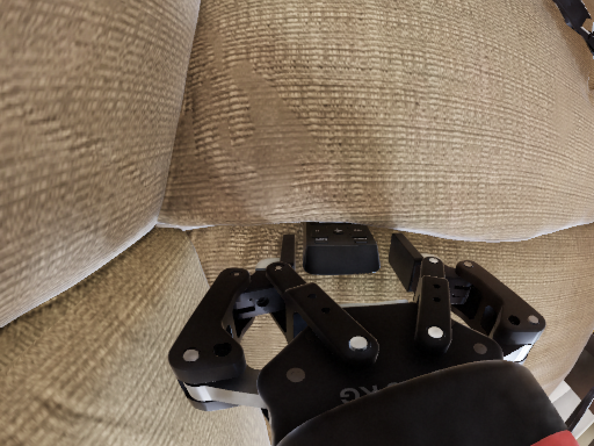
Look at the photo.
1. is point [254, 149] closer than 30 cm to the camera
Yes or no?
yes
2. is point [212, 175] closer than 6 cm to the camera
Yes or no?
no
3. is point [456, 28] closer than 20 cm to the camera
Yes or no?
yes
4. is point [174, 128] closer than 5.1 cm to the camera
Yes or no?
no
5. is point [366, 311] closer than 20 cm to the camera
Yes or no?
yes
6. is point [265, 216] closer than 7 cm to the camera
Yes or no?
no
7. Tell me the distance between the camera and point [556, 328]. Use centimetres. Round it.
20
